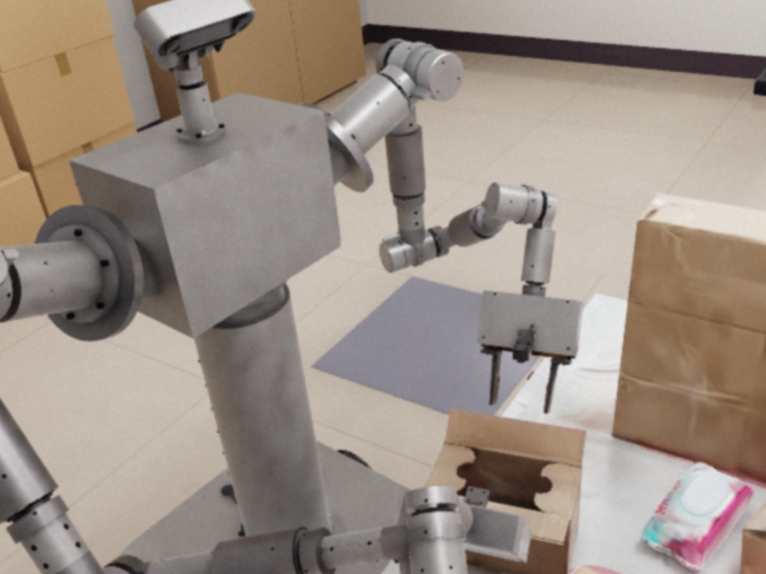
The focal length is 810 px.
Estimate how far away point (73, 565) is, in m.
0.821
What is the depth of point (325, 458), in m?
1.731
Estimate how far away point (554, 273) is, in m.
2.859
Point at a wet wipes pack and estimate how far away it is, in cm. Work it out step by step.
Location: (681, 512)
Endpoints: (668, 555), (724, 474)
Span in pixels = sqrt((724 - 668)**2 + (555 - 474)**2) = 98 px
True span ~ 15.3 cm
Depth = focal length * true span / span in pixels = 810 * 15.3 / 98 = 126.5 cm
